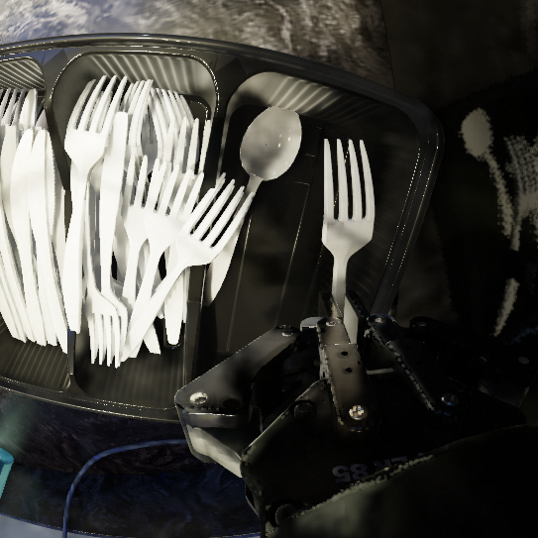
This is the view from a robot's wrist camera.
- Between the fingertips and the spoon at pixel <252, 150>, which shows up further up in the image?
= the spoon at pixel <252, 150>
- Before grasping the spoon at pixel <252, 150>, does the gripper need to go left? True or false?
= true
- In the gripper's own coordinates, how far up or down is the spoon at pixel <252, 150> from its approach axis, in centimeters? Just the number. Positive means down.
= -8.8
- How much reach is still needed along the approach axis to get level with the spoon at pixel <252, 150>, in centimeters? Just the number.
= 4.4
